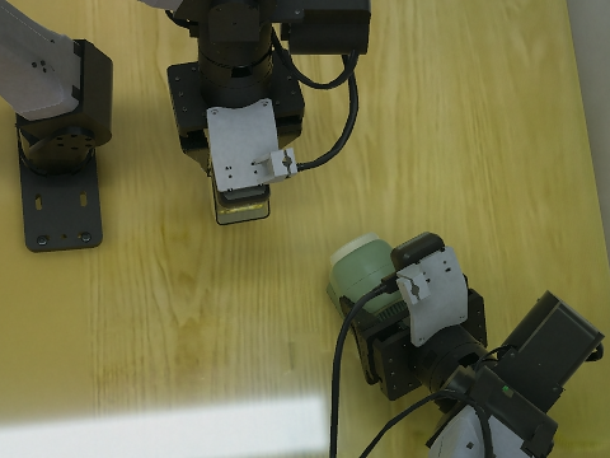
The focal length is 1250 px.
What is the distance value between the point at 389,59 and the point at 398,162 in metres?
0.11

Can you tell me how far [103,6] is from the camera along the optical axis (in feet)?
3.96

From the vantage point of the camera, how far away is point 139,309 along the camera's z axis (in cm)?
111.7

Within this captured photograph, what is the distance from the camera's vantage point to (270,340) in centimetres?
112.6

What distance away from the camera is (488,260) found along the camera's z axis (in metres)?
1.18

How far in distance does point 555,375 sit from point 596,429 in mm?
236

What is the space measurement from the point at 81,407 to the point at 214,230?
0.20 m

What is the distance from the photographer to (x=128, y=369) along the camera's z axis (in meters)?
1.10

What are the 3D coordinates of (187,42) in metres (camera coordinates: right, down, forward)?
(-0.114, -0.181, 1.209)

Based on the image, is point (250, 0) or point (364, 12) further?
point (364, 12)

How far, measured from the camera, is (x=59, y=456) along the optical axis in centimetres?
106.6

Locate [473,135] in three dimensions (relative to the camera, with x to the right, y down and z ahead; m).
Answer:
(0.164, -0.091, 1.223)

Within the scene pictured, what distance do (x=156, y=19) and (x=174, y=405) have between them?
378mm

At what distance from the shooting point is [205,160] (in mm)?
1034

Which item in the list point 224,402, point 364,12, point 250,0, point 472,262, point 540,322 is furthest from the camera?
point 472,262

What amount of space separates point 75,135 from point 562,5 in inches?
21.38

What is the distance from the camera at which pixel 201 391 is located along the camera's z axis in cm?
110.2

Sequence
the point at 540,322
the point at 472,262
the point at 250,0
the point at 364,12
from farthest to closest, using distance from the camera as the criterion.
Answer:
the point at 472,262 → the point at 540,322 → the point at 364,12 → the point at 250,0

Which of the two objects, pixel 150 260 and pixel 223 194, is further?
pixel 150 260

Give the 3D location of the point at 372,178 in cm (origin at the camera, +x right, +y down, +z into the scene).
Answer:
(6.5, -4.8, 119.2)

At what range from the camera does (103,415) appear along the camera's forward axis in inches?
42.61

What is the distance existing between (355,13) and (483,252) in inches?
14.44
